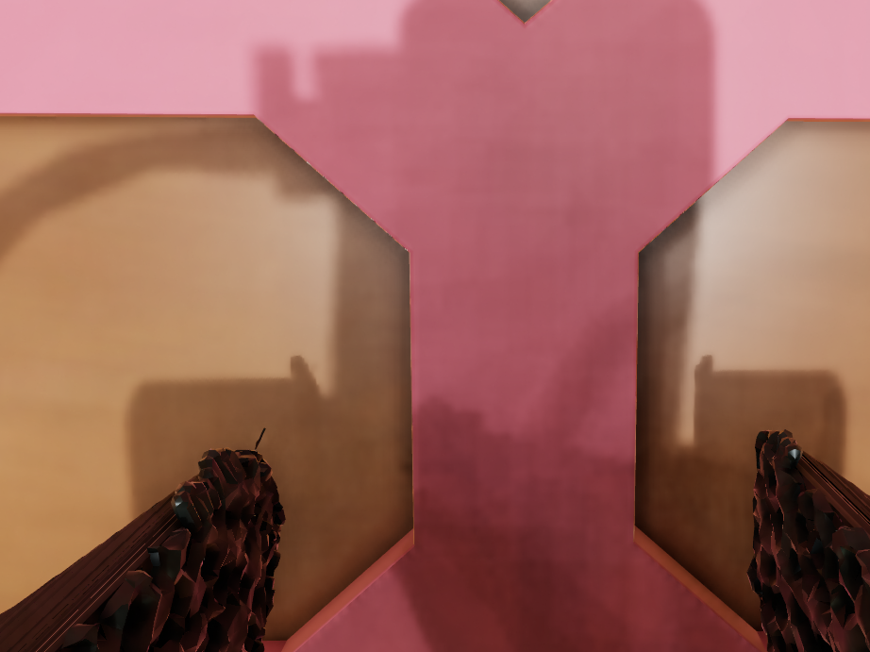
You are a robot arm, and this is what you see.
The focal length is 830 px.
Question for the scene: gripper goes 0.059 metres ahead in its facing direction — is point (x=16, y=123) still beyond it?
no
Question for the scene: gripper goes 0.02 metres ahead in its facing direction — is point (x=394, y=571) still beyond it?
no
In the image from the wrist camera, what shift lines the gripper up on point (x=16, y=123)? Use a full sentence.
The in-plane displacement between the gripper axis and point (x=16, y=123) amounts to 0.07 metres to the left and 0.03 metres up.
You're trying to reach point (x=394, y=571). Move left or right? Use a full sentence.
With respect to the fingers, point (x=394, y=571) is located on the left.
